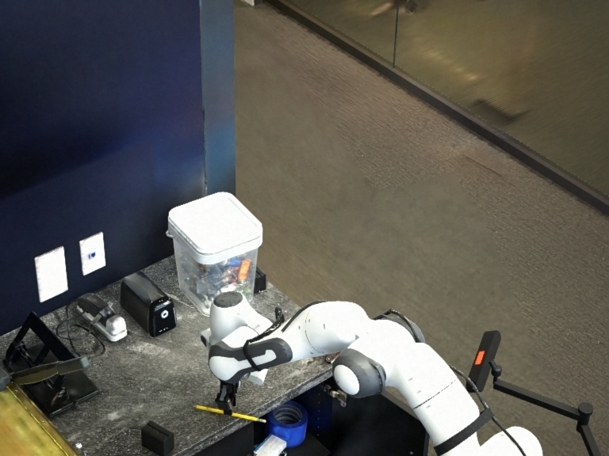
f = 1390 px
The distance between the camera and the clear plastic bin @ (212, 274) comes out to 3.57m.
Of the dark grey block @ (152, 434) and the spot at (365, 356), the one nearer the lens is the spot at (365, 356).
In this photo, of the spot at (348, 332) and the spot at (175, 19), the more distant one is the spot at (175, 19).
The image puts the spot at (131, 352) at a depth of 3.56m.
Measured from the camera, the spot at (231, 165) is 3.85m away.
